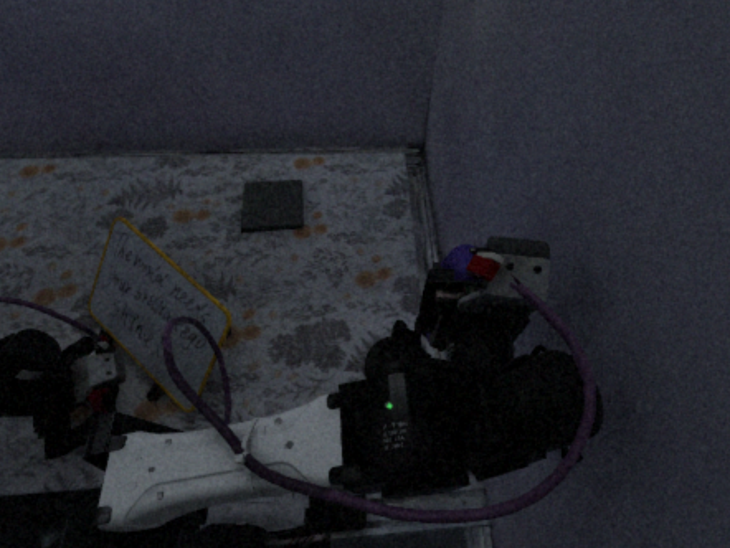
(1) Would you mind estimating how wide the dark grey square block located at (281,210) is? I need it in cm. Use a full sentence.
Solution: In reality, the dark grey square block located at (281,210) is 13.1 centimeters wide.
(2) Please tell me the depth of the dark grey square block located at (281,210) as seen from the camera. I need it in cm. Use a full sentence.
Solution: The dark grey square block located at (281,210) is at a depth of 101.4 centimeters.
